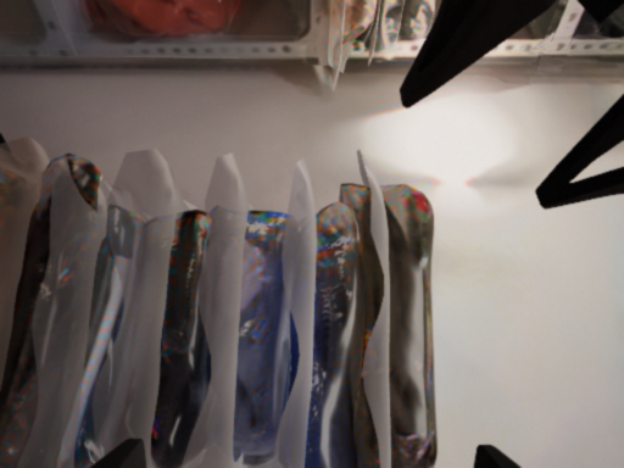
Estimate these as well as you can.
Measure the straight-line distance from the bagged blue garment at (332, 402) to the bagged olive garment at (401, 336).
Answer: about 53 mm
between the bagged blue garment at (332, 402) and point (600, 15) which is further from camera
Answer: the bagged blue garment at (332, 402)
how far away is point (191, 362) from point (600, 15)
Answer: about 261 mm
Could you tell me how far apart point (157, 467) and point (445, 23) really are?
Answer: about 264 mm
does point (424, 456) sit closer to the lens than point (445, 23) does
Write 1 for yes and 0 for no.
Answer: 0
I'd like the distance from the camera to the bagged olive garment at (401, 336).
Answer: about 293 mm
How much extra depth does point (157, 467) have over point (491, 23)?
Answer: about 93 mm
